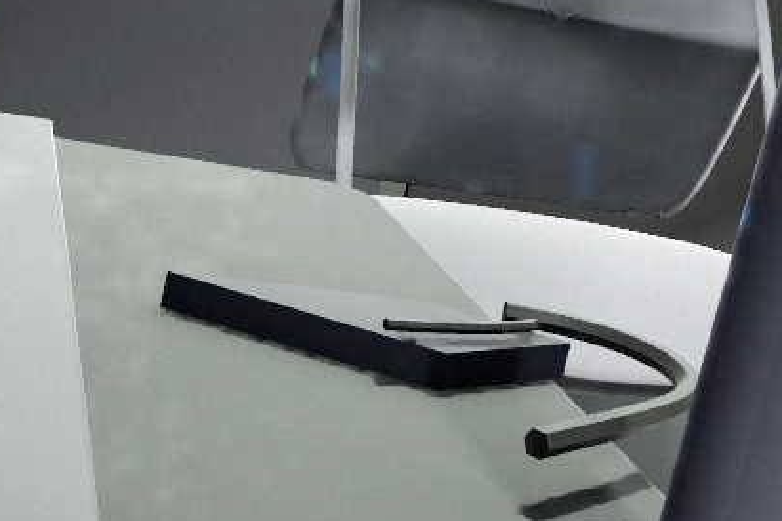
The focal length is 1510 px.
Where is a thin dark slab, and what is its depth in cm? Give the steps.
Pixel: (317, 331)
Opposite edges: (167, 272), (548, 379)
Apparent span = sqrt((548 - 167)^2 + (379 - 272)^2) = 396 px
True span ≈ 12.5 cm
Distance = focal length * true span / apparent span = 1510 * 12.5 / 396 = 47.7 cm
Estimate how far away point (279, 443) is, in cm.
38.2
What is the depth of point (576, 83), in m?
1.566
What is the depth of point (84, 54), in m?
1.986
